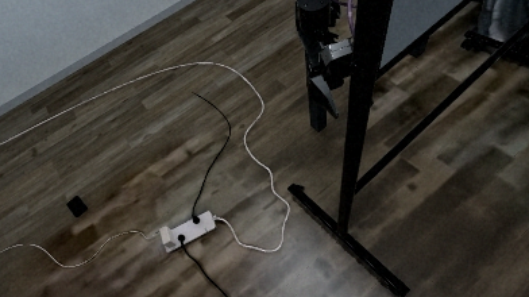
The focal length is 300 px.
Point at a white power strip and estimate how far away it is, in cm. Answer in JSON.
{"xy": [195, 231], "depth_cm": 130.4}
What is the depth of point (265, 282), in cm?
116.4
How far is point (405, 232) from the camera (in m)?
1.160
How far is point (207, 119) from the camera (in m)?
1.673
